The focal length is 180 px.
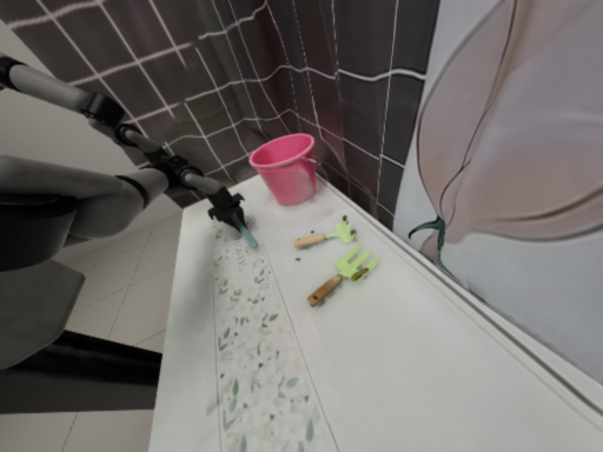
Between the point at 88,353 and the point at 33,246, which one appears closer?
the point at 33,246

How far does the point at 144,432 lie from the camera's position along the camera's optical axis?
858mm

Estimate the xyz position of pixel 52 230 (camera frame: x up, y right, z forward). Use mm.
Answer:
(-4, -232, 166)

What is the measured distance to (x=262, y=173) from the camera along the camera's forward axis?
1.722ft

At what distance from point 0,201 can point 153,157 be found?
480mm

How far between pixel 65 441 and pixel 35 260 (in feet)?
5.31

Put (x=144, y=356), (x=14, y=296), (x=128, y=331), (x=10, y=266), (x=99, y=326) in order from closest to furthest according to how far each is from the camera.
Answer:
(x=10, y=266) → (x=14, y=296) → (x=144, y=356) → (x=128, y=331) → (x=99, y=326)

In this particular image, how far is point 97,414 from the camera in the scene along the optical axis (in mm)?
960

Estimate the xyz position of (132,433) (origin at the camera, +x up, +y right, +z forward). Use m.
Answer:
(-1.012, -0.823, 0.866)

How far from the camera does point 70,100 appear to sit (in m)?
0.41

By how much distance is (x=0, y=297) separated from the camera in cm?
27.0

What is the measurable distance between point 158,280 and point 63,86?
156.4cm

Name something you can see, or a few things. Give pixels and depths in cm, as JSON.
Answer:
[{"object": "pink bucket", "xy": [289, 187], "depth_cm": 53.7}, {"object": "green hand rake", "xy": [346, 228], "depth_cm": 46.0}, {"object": "green hand fork", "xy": [318, 297], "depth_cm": 34.2}]

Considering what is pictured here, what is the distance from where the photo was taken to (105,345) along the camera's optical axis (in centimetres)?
47.3

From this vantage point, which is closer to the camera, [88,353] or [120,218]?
[120,218]

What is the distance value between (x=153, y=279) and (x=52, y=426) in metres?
0.87

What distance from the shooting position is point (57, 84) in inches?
15.86

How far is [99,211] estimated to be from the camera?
0.681 ft
